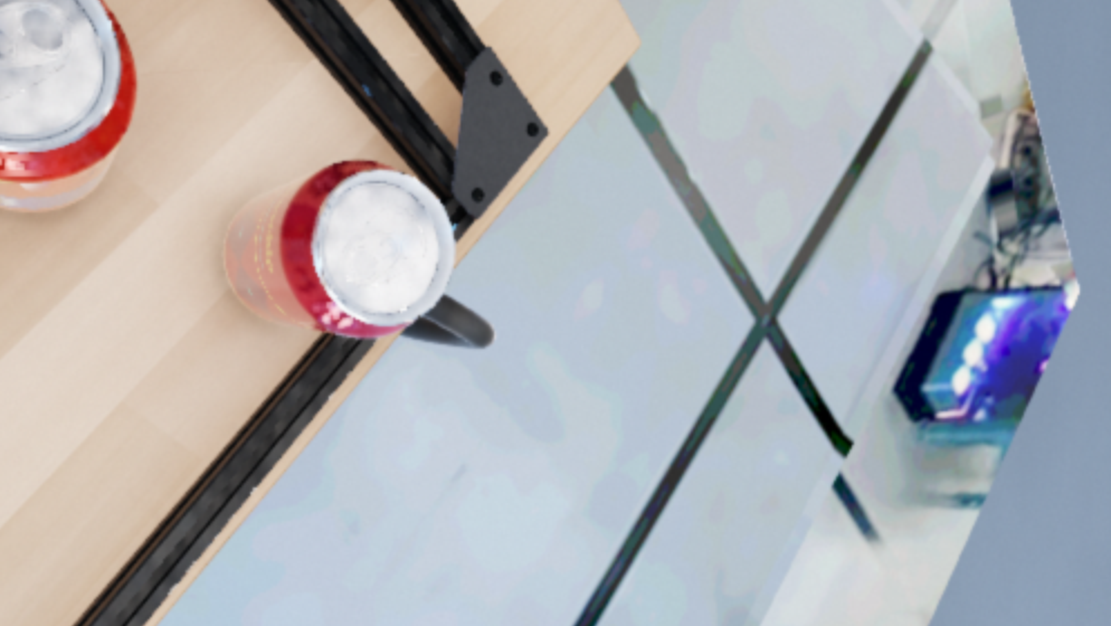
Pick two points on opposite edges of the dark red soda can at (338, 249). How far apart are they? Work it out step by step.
True size ≈ 6.3 cm
Edges: (325, 333), (354, 158)
Size in the image = √((354 − 325)² + (333 − 158)²) = 177 px
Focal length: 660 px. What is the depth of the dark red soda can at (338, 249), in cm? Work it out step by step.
Depth = focal length × true size ÷ size in the image = 660 × 6.3 ÷ 177 = 23.5 cm
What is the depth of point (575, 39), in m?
0.417
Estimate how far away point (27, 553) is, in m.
0.288
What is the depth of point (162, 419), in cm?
31.1
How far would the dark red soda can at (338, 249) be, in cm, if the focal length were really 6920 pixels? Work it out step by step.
Depth = focal length × true size ÷ size in the image = 6920 × 6.3 ÷ 177 = 246.3 cm
